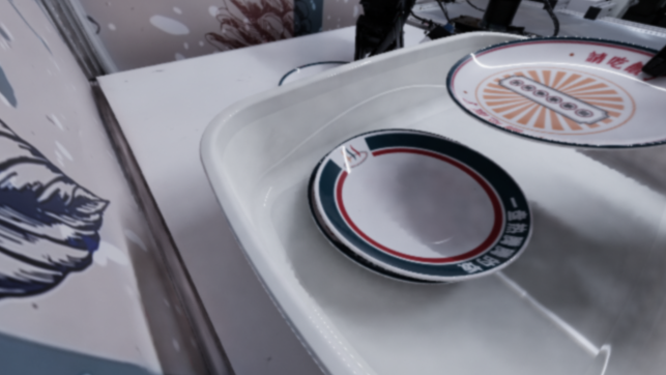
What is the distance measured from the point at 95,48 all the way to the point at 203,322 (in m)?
0.542

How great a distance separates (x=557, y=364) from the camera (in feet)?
0.577

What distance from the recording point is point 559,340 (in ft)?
0.613

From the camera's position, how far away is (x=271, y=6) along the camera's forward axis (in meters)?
0.617

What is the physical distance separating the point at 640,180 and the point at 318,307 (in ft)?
1.266

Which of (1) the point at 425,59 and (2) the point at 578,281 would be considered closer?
(2) the point at 578,281

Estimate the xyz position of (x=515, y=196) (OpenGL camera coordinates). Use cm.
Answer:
(15.5, -0.8, -23.7)

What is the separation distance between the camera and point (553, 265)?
0.229 metres

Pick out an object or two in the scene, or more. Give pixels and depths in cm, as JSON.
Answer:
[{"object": "dark rimmed white plate", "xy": [474, 215], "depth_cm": 23.5}]

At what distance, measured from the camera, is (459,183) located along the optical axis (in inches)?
10.42

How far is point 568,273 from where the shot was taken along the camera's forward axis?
224 mm

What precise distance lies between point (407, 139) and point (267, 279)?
0.235 meters

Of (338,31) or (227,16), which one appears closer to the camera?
(227,16)

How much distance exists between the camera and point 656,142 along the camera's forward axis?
0.172 meters

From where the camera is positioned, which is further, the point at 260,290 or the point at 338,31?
the point at 338,31

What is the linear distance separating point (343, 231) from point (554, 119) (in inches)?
7.38

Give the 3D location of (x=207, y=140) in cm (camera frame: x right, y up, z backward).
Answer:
(-8.5, 3.2, -18.4)

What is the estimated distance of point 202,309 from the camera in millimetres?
213
